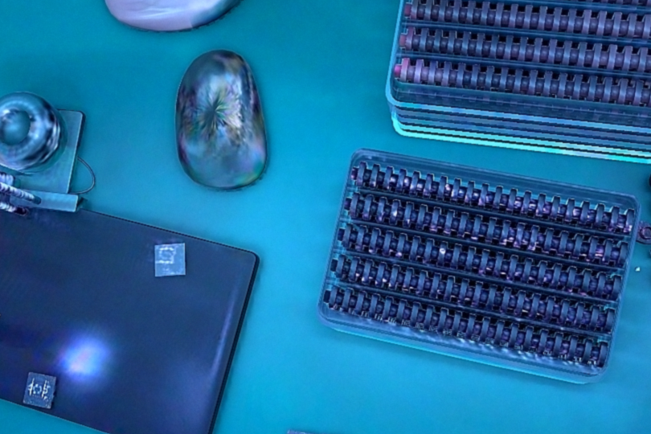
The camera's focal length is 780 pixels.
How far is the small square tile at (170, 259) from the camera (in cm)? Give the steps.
True span ≈ 3.8 cm
Edge pixels: (170, 244), (170, 275)
Apparent span = 275 - 244 = 31 px
Distance = focal length * true span / apparent span = 780 * 3.8 / 31 = 95.6 cm
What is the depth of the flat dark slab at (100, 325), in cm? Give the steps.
True span ≈ 25.2 cm
Edge pixels: (72, 421), (133, 221)
Apparent span = sqrt((133 - 72)^2 + (421 - 221)^2) = 209 px
Distance = focal length * true span / apparent span = 780 * 25.2 / 209 = 94.0 cm
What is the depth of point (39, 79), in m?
1.02
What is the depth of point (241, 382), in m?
0.92
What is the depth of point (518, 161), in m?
0.90
